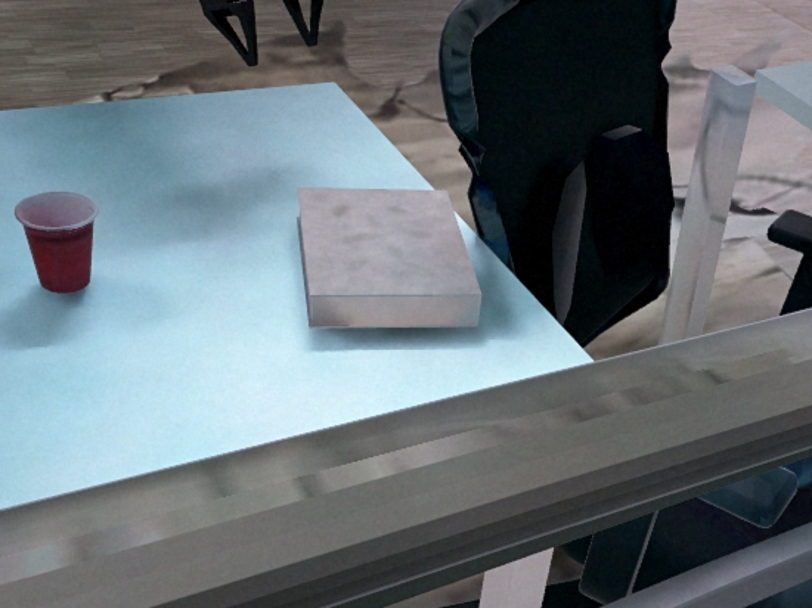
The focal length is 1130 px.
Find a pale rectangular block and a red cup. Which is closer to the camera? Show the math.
Pale rectangular block: at (371, 232), depth ≈ 119.8 cm
Red cup: at (65, 229), depth ≈ 104.6 cm
Compare the depths: 104.6 < 119.8
Closer to the camera: red cup
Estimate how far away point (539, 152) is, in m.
1.372
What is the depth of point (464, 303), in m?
1.135
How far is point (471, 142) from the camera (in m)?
1.235
